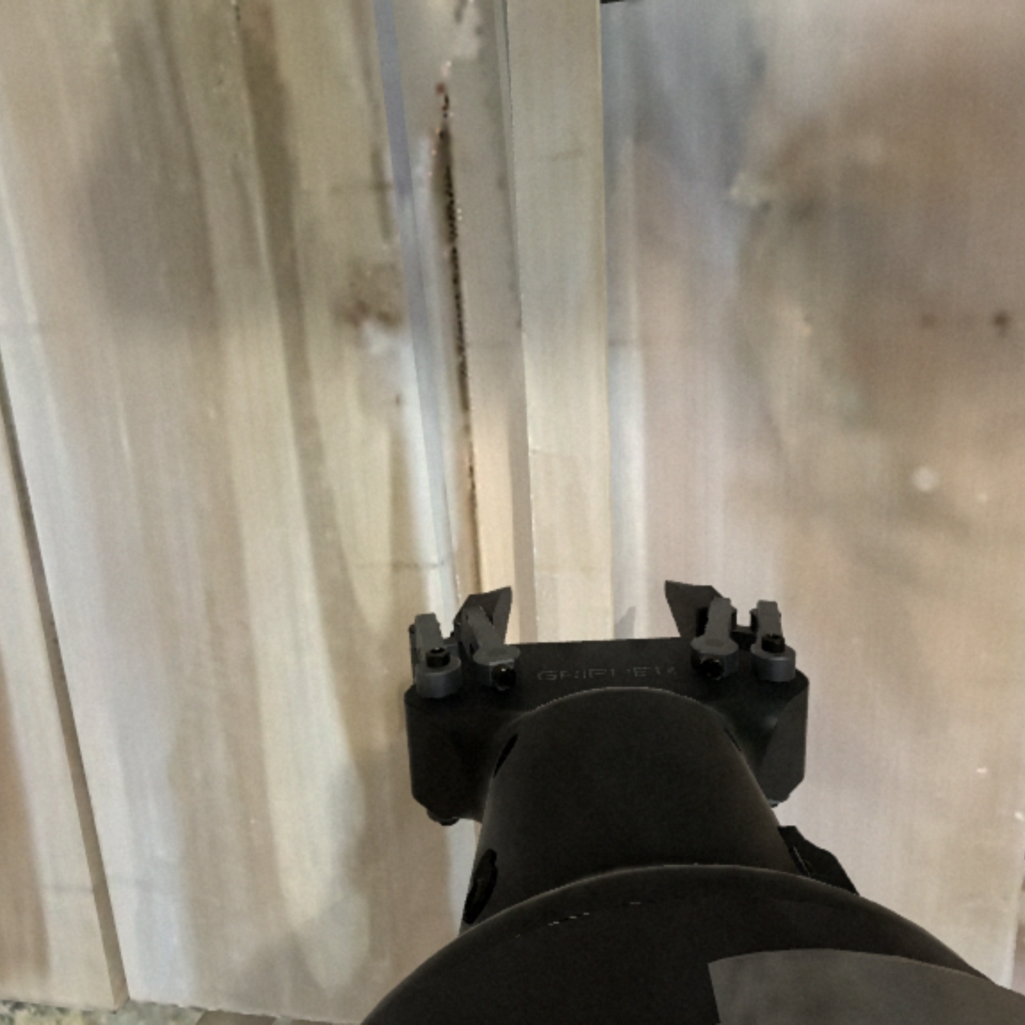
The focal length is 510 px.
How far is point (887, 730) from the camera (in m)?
0.26
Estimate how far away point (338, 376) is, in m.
0.24
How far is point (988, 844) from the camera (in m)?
0.27
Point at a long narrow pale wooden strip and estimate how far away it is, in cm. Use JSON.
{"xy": [568, 486], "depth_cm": 22.5}
